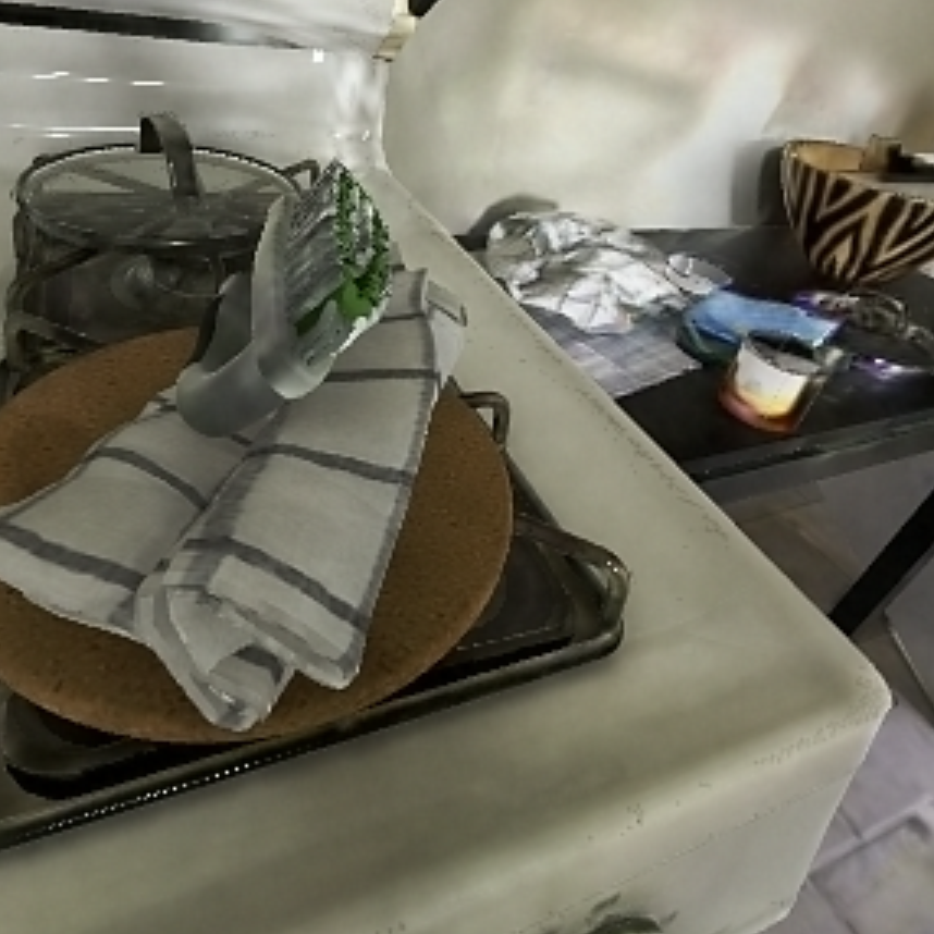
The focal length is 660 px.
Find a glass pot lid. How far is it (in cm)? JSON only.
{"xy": [197, 207], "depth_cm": 37.0}
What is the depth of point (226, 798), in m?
0.183
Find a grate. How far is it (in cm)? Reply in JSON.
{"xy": [543, 530], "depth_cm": 22.8}
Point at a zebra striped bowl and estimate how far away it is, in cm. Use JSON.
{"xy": [916, 240], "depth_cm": 91.0}
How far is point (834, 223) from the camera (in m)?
0.953
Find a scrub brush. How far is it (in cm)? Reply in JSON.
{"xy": [243, 334], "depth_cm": 21.2}
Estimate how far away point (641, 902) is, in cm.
21.1
